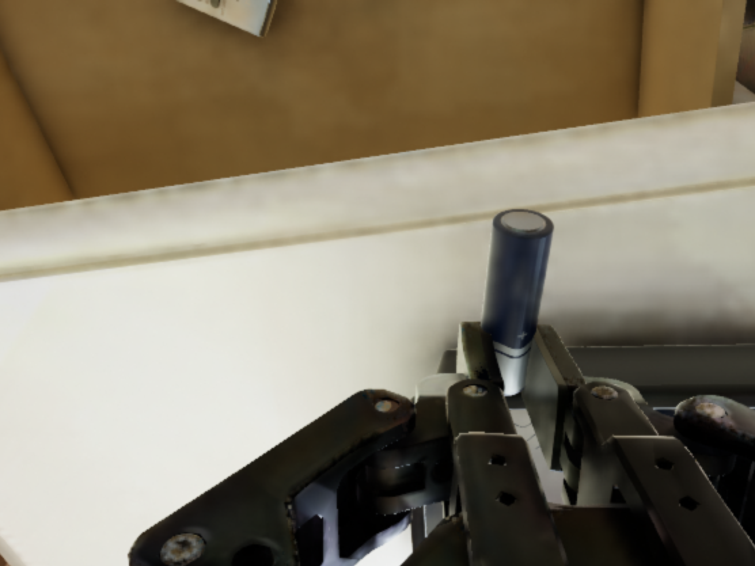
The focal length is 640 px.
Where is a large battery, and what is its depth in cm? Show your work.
Pixel: (518, 316)
Endpoints: (483, 298), (540, 305)
Apparent size = √((540 − 483)² + (305 − 298)²) = 57 px
Physical size ≈ 1.4 cm
Distance = focal length × physical size / apparent size = 640 × 1.4 / 57 = 15.7 cm
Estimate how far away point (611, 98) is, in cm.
37.8
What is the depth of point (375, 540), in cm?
12.2
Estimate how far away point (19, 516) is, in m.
0.357
